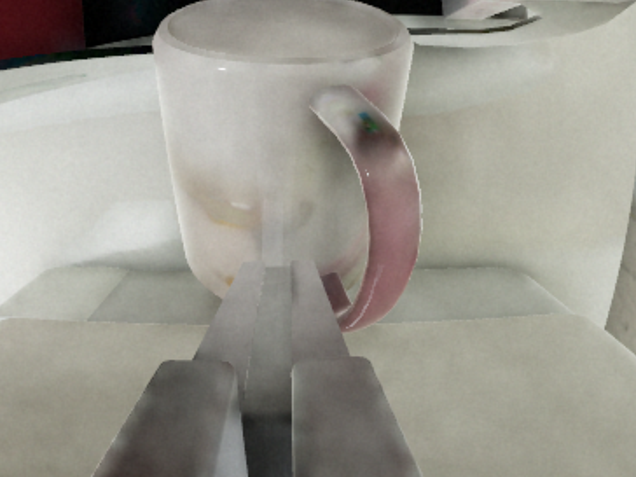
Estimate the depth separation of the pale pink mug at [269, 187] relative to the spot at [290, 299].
0.056 metres
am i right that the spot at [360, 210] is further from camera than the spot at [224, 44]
Yes
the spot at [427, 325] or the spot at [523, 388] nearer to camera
The spot at [523, 388]
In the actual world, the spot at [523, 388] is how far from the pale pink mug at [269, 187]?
0.101 metres
